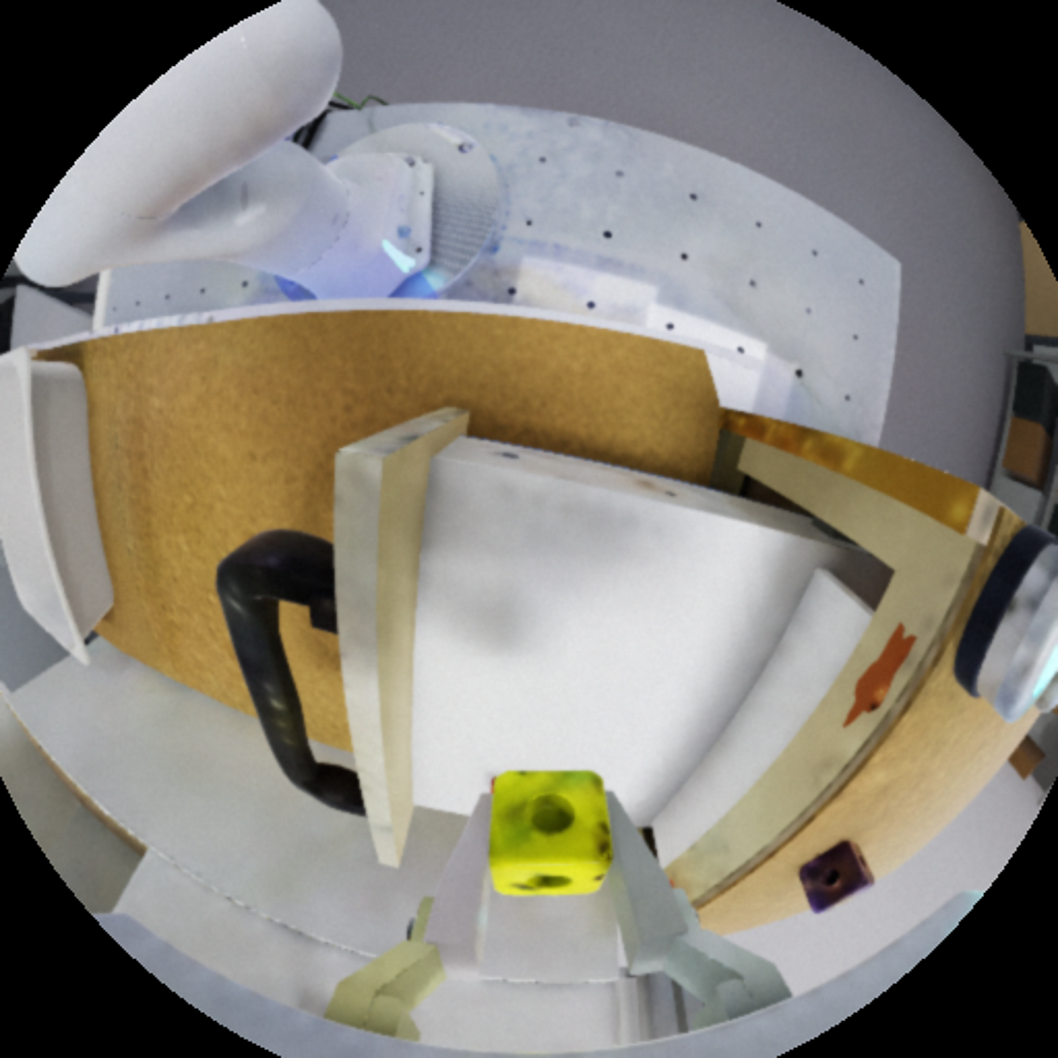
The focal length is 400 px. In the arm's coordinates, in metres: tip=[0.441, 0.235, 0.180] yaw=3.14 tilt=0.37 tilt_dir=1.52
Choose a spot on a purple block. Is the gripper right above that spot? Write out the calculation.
Purple block: at (825, 870)
Going straight down, the gripper lands at: (544, 644)
Error right in the image ≈ 0.161 m
Error up in the image ≈ -0.090 m
Image right, in the arm's axes = (cos(yaw), sin(yaw)) = (cos(3.14), sin(3.14)) = (-1.000, 0.002)
Image up, in the arm's axes = (-sin(yaw), cos(yaw)) = (-0.002, -1.000)
Move = error right * image right + error up * image up = 0.161 * (-1.000, 0.002) + (-0.090) * (-0.002, -1.000) = (-0.161, 0.090) m
Goal = tip + move = (0.441, 0.235) + (-0.161, 0.090) = (0.280, 0.325) m
Length of the move = sqrt((-0.161)^2 + 0.090^2) = 0.184 m
Lined up (within 0.02 m)? 0.184 >= 0.02, so no
